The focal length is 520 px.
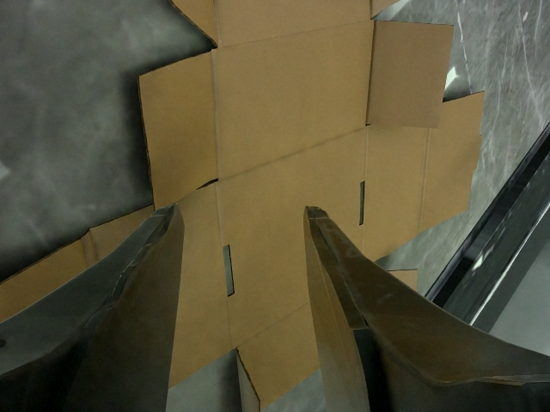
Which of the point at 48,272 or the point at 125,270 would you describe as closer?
the point at 125,270

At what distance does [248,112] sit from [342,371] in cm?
16.2

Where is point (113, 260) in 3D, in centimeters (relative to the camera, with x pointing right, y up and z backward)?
(-3.3, -1.1, -10.4)

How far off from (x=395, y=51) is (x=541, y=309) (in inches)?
20.45

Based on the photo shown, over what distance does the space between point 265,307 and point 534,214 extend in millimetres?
378

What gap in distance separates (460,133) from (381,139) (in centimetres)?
8.6

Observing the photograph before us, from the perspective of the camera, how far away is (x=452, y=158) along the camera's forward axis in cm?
37.4

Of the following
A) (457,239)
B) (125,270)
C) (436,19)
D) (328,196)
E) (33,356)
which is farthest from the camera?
(457,239)

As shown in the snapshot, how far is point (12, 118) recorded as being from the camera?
0.174 meters

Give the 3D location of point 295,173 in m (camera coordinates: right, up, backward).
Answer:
(0.011, 0.017, -0.272)

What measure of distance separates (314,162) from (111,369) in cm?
20.7

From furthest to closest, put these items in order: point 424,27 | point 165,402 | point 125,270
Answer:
point 424,27 > point 165,402 > point 125,270

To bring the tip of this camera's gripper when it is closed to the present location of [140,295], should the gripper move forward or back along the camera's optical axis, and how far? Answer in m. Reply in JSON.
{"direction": "back", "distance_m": 0.035}

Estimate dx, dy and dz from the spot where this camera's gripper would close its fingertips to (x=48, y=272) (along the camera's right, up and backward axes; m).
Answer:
(-0.073, -0.027, -0.050)

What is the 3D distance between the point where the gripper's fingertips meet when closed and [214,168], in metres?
0.097

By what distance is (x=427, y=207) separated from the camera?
0.376 m

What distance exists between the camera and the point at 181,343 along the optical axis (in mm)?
254

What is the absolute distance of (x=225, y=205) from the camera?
246 mm

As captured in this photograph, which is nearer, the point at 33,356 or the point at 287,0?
the point at 33,356

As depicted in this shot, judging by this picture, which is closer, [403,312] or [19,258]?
[403,312]

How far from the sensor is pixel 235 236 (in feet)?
0.841

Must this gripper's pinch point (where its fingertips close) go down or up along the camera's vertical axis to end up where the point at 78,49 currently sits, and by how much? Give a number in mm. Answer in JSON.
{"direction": "up", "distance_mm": 53}

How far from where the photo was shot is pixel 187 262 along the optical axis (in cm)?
24.1

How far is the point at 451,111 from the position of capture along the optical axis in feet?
1.159

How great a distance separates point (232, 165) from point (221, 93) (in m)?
0.035

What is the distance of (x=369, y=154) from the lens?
312mm

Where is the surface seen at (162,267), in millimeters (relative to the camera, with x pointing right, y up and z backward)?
(-27, -15, -123)
